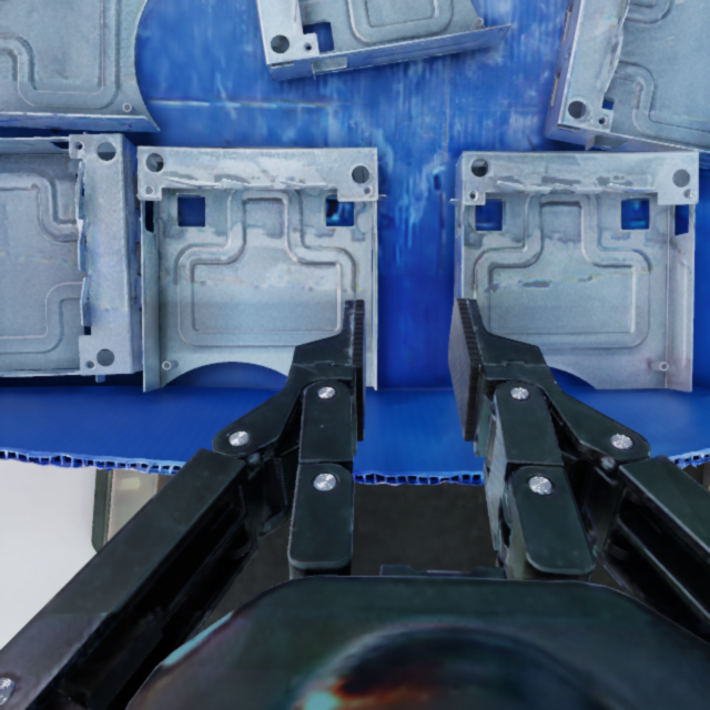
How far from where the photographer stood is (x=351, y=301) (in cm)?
15.8

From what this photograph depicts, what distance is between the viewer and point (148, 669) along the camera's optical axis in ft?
0.298

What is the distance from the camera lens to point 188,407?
268mm

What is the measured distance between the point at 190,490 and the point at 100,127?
9.58 inches

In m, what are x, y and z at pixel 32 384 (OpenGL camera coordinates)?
(-0.167, -0.015, -0.298)

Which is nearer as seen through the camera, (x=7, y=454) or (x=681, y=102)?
(x=7, y=454)

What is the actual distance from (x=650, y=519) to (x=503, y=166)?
19.9 centimetres

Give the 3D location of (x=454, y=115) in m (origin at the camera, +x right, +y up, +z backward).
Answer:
(0.050, 0.119, -0.288)

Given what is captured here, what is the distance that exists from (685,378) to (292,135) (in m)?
0.225

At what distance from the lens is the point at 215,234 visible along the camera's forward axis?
0.287 m

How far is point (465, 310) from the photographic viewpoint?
0.152m

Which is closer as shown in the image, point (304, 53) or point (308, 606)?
point (308, 606)

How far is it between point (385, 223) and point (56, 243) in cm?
16.4

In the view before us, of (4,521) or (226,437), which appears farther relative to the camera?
(4,521)

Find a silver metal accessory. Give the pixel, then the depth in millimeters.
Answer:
(582,318), 291 millimeters

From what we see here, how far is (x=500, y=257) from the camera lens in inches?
11.34

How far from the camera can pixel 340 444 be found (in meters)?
0.107

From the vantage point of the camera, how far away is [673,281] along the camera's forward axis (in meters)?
0.285
